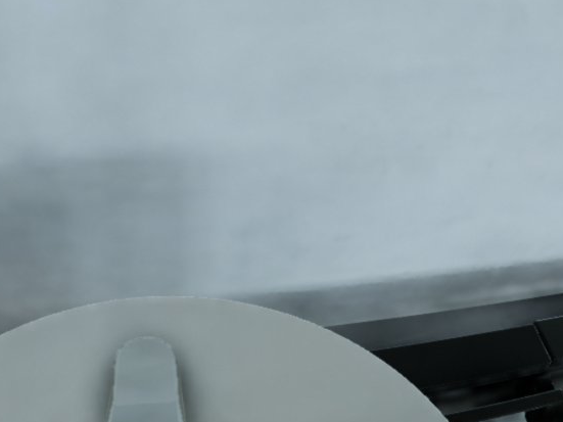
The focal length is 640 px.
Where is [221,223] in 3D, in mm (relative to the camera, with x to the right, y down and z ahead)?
(-32, 7, 344)

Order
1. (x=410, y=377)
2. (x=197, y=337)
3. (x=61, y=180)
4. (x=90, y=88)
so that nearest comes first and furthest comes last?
1. (x=197, y=337)
2. (x=90, y=88)
3. (x=61, y=180)
4. (x=410, y=377)

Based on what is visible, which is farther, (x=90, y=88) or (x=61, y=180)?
(x=61, y=180)

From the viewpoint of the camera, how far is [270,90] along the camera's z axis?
296 millimetres

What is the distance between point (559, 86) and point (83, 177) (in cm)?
26.2

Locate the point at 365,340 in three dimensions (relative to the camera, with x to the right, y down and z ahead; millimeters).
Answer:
(58, 86, 425)

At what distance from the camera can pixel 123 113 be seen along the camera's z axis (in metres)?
0.284

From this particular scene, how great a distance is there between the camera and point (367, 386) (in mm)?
199

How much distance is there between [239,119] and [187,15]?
0.060 m

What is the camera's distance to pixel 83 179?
0.302 metres

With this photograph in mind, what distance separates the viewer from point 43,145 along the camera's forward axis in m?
0.283

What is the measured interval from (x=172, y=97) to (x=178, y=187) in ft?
0.175

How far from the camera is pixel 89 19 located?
0.249 meters

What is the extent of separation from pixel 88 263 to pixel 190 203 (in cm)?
6.8

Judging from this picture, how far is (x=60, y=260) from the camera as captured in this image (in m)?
0.334

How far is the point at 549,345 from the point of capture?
0.378m

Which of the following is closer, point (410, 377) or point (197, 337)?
point (197, 337)
